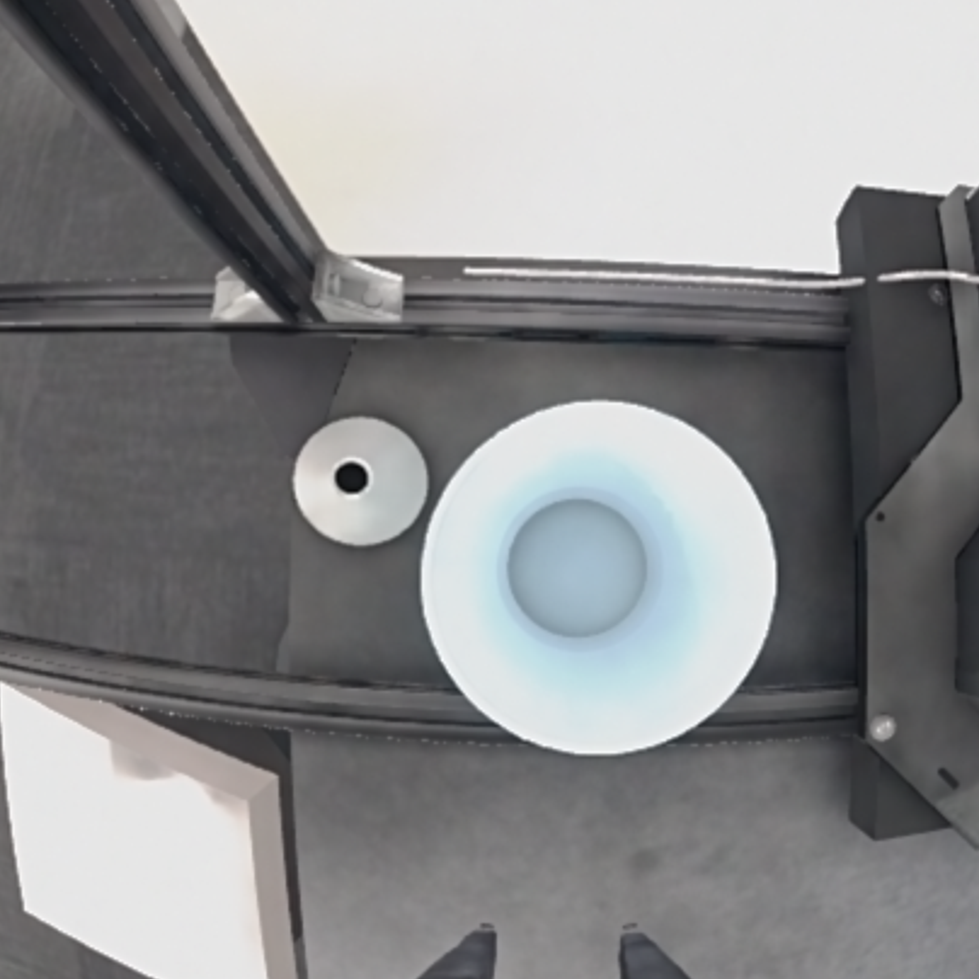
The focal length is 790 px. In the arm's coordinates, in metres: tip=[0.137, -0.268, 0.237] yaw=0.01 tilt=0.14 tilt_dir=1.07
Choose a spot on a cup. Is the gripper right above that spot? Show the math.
Cup: at (631, 609)
Spot straight below the gripper: (543, 760)
Offset right in the image ≈ 0.035 m
Offset up in the image ≈ 0.064 m
Image right, in the arm's axes = (cos(yaw), sin(yaw)) = (cos(0.01), sin(0.01)) = (1.000, 0.010)
Image up, in the arm's axes = (-sin(yaw), cos(yaw)) = (-0.010, 1.000)
Move = offset right × image right + offset up × image up = 0.035 × (1.000, 0.010) + 0.064 × (-0.010, 1.000) = (0.034, 0.064) m
Goal = tip + move = (0.137, -0.268) + (0.034, 0.064) = (0.171, -0.204) m
Distance to move = √(0.034² + 0.064²) = 0.072 m
Lined up (within 0.02 m)? 0.072 ≥ 0.02, so no
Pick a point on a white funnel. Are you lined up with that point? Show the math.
White funnel: at (369, 439)
Spot straight below the gripper: (543, 760)
Offset right in the image ≈ -0.071 m
Offset up in the image ≈ 0.131 m
Image right, in the arm's axes = (cos(yaw), sin(yaw)) = (cos(0.01), sin(0.01)) = (1.000, 0.010)
Image up, in the arm's axes = (-sin(yaw), cos(yaw)) = (-0.010, 1.000)
Move = offset right × image right + offset up × image up = -0.071 × (1.000, 0.010) + 0.131 × (-0.010, 1.000) = (-0.072, 0.130) m
Goal = tip + move = (0.137, -0.268) + (-0.072, 0.130) = (0.065, -0.138) m
Distance to move = √((-0.072)² + 0.130²) = 0.149 m
Lined up (within 0.02 m)? 0.149 ≥ 0.02, so no
